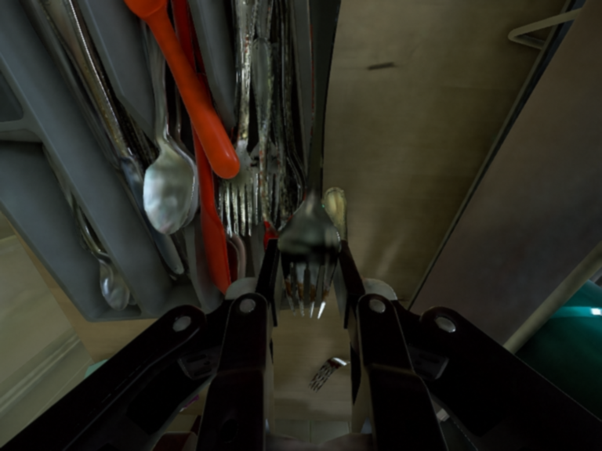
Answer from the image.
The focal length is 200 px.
Distance of the red utensil seen at x=208, y=223 from the lens? Tell me briefly.
=> Roughly 16.9 cm from the viewpoint.
Length of the straight line joining the orange utensil seen at x=209, y=123 and the silver knife seen at x=71, y=39? Tell me briefly.
=> Somewhere around 9.8 cm.
What's the distance from my viewpoint to the silver spoon seen at x=163, y=174? Tell me briefly.
=> Its depth is about 16.6 cm.
For point x=170, y=267 and the fork seen at x=298, y=235, which is farther from the camera? Tell me briefly.
=> Point x=170, y=267, it's more distant.
depth from camera for point x=335, y=285
Tell me briefly.
=> It's 9.8 cm away.
Give me the range from the camera to the orange utensil seen at x=209, y=123. Tell me briefly.
=> It's 14.0 cm away.
